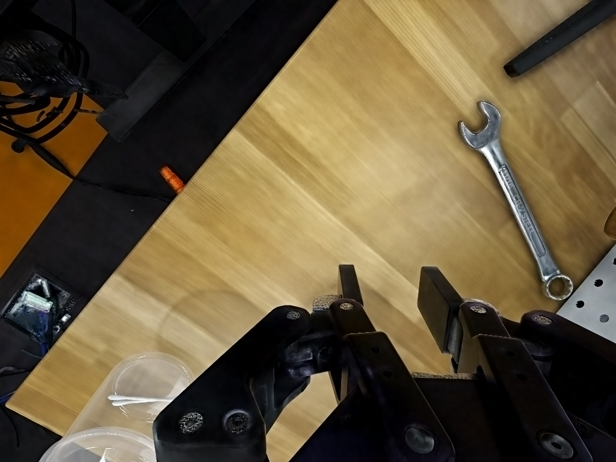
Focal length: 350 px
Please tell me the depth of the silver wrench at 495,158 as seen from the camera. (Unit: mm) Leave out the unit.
298
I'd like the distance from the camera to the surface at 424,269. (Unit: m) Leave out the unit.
0.160
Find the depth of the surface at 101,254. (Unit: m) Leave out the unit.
1.051
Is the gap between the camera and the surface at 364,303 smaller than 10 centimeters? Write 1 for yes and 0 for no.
0
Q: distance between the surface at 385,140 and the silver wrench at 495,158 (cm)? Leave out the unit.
9.5
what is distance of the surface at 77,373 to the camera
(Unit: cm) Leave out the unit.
33.0
